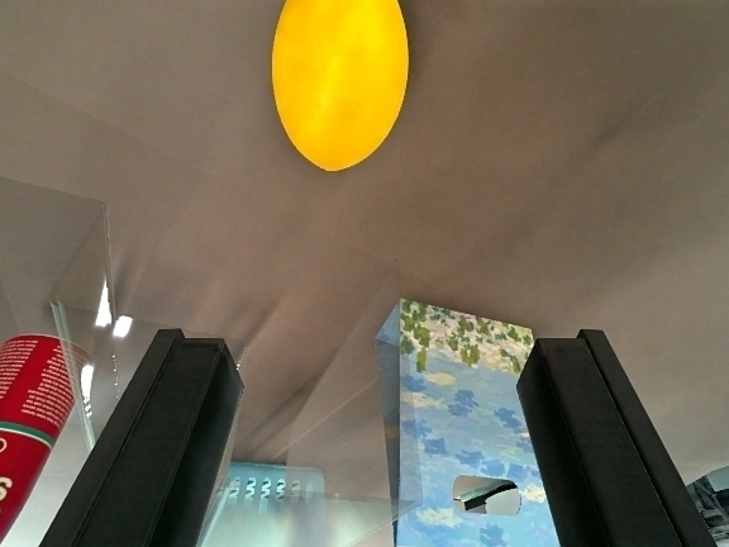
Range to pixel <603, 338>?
About 8.1cm.
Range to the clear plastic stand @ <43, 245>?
About 21.7cm.
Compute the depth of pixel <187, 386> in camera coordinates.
About 7.7cm.
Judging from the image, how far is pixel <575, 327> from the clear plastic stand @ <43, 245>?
About 37.1cm.
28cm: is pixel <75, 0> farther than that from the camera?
No.
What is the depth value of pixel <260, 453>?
About 50.8cm.
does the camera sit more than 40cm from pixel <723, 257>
No.
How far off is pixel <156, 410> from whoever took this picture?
About 7.3cm.
